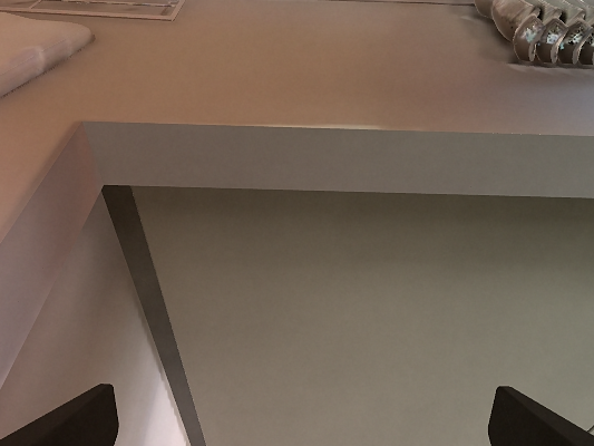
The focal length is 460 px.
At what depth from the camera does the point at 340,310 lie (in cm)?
38.2

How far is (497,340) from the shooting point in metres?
0.410

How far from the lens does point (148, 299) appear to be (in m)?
0.408

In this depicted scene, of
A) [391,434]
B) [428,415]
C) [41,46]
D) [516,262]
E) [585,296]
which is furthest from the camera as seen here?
[391,434]

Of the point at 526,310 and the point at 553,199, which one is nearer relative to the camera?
the point at 553,199

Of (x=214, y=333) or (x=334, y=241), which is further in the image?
(x=214, y=333)

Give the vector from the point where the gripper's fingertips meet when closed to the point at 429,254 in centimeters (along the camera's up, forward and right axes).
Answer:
(2.0, 22.5, 9.5)

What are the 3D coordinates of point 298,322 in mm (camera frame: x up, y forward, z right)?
(-86, 395, 1)

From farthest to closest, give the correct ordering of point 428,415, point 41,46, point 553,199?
point 428,415 > point 553,199 > point 41,46

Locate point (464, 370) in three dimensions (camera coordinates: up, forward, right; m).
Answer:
(-0.144, 0.448, 0.163)

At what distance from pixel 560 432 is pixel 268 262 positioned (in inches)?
10.63

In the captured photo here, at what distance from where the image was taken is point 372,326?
0.397 meters

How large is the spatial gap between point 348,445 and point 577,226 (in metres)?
0.406

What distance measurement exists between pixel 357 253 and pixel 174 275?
14.1 cm

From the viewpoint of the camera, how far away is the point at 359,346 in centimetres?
42.0

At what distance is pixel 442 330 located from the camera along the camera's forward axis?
40.1 centimetres

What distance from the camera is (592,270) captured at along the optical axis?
1.125ft

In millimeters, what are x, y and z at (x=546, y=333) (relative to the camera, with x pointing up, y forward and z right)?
(-98, 402, 220)

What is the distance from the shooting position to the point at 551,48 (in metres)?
0.274

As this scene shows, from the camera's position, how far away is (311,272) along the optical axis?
1.145 ft

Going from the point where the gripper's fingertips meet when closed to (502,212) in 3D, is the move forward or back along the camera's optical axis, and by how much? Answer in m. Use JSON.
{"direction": "forward", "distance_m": 0.195}

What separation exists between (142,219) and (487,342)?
1.033 feet

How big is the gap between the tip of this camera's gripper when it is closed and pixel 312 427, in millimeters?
478

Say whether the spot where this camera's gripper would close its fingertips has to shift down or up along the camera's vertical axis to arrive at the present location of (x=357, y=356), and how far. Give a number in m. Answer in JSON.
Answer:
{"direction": "down", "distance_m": 0.082}

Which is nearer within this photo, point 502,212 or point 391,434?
point 502,212

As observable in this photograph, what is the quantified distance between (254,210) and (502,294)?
211mm

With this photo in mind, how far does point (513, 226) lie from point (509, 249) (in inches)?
0.89
